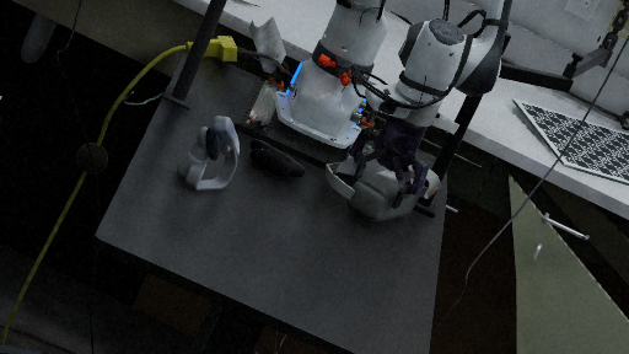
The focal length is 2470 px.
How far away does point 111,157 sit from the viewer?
5724 millimetres

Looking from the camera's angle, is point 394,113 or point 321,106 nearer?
point 394,113

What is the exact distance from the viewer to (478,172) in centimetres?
514.6

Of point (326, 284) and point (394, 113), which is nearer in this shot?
point (326, 284)

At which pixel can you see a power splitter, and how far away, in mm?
(231, 51), 4958 mm

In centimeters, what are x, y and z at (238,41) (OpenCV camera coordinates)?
(-15.8, -28.4, 516.5)

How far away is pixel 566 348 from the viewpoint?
5191 mm

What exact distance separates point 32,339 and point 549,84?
1391 mm

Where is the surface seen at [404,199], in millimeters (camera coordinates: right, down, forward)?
(166, 42, 4528)

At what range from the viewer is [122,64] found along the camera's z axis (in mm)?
5662

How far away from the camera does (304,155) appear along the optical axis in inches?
183.14

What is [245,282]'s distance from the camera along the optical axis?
3.964m

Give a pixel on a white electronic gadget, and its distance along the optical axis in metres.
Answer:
(213, 144), 4.234 metres

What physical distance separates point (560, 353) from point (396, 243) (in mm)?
877

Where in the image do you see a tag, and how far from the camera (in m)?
[273, 42], 4.985 m

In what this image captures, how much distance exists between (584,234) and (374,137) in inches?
32.14

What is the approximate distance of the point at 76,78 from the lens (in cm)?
568.9

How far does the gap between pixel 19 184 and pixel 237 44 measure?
0.863 metres

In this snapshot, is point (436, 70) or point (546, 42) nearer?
point (436, 70)

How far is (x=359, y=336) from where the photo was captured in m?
3.959
